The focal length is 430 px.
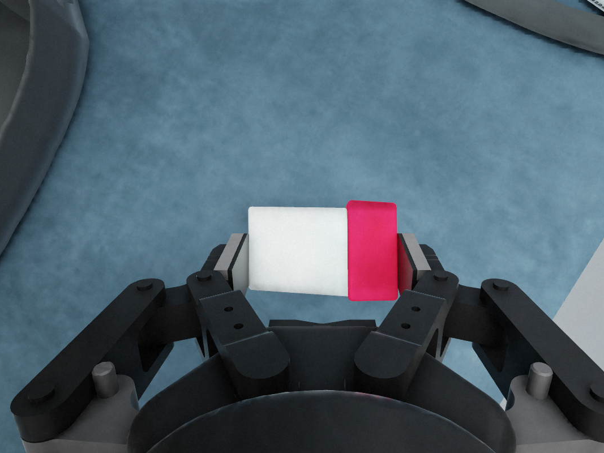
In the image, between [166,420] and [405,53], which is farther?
[405,53]

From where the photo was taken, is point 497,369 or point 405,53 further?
point 405,53

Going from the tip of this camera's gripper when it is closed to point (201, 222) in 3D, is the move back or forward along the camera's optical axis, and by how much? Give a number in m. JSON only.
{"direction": "forward", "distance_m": 0.083}

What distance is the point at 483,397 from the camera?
94 millimetres

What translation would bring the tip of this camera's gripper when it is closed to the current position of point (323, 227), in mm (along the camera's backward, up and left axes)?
(3, 11, 0)

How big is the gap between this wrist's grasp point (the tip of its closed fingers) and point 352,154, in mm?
102

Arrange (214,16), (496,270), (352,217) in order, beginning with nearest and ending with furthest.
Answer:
(352,217) → (496,270) → (214,16)

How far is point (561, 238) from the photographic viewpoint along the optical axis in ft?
0.850

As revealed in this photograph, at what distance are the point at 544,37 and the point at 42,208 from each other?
0.340m

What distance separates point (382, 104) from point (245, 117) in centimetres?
8.9

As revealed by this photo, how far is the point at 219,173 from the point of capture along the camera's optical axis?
0.274 metres

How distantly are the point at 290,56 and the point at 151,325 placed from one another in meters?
0.200

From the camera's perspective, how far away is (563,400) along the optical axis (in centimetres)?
9.6

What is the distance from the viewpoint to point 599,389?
0.091 meters

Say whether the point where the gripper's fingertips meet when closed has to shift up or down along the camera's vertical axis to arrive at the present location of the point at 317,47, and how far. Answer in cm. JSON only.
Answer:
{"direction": "up", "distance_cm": 12.8}

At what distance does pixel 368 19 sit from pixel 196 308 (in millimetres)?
226

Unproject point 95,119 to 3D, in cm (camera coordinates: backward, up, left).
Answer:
(-28.0, 6.9, 13.2)

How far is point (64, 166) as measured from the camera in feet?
0.917

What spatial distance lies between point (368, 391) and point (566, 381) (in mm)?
47

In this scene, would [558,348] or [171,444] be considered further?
[558,348]

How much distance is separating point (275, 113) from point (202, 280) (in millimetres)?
159

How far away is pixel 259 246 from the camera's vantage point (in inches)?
7.37

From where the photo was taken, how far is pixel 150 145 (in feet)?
0.910

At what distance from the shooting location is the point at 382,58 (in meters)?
0.273

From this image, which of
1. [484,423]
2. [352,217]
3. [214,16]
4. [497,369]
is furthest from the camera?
[214,16]

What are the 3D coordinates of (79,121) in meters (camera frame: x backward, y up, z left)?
(-0.281, 0.067, 0.142)

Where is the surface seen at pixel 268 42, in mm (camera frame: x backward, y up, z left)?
(-277, 119, 22)
